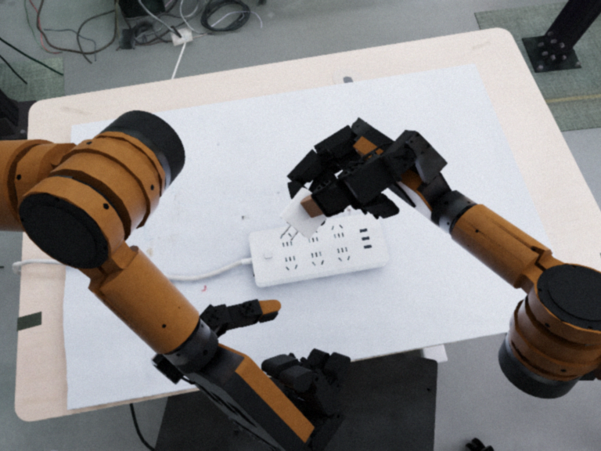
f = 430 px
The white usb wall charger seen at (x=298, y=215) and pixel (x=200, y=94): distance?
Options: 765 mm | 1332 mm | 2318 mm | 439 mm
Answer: 439 mm
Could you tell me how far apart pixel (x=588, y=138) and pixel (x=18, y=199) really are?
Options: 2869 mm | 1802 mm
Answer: 1802 mm
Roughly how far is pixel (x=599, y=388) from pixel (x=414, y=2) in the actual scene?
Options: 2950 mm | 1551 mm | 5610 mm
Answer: 1551 mm
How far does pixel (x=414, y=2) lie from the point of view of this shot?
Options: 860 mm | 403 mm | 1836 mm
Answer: 1836 mm
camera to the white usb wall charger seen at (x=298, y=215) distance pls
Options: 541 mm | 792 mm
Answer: 541 mm
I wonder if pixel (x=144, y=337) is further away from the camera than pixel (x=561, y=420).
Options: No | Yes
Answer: No
